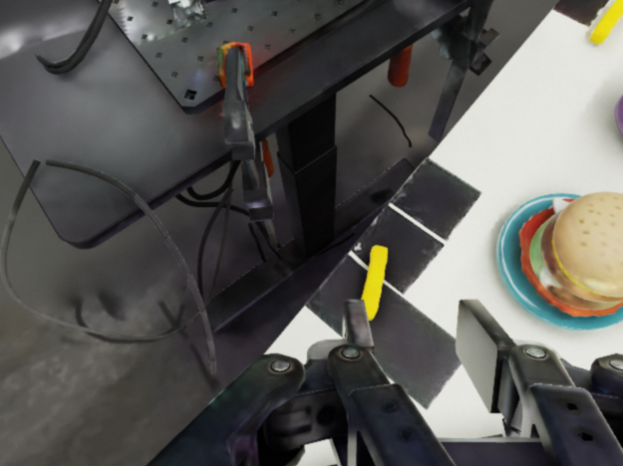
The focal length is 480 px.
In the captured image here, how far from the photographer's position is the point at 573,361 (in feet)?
1.04

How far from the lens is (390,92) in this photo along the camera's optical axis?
132.5 centimetres

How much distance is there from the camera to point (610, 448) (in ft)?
0.28

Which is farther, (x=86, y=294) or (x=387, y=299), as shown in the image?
(x=86, y=294)

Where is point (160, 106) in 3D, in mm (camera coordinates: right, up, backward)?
(-126, 106, -398)

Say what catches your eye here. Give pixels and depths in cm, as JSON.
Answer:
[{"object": "yellow stick", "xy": [374, 293], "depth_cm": 32.8}, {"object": "tomato slice", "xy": [525, 259], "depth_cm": 31.7}, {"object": "burger patty", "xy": [547, 248], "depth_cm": 29.8}]

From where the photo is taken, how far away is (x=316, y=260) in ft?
3.83

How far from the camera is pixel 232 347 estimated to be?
3.625 ft

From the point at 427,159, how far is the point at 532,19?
1.28m

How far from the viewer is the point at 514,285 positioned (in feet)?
1.07

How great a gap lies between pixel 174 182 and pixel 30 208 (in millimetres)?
1087

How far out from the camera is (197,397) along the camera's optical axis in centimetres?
107.0

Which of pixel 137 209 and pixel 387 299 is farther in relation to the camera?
pixel 137 209

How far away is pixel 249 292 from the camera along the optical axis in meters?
1.07

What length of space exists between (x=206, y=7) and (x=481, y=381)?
39.2 cm

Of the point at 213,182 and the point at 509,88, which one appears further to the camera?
the point at 213,182

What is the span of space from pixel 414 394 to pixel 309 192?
1.648 ft

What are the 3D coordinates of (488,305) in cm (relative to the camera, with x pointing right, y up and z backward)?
(12.4, -5.1, -33.5)
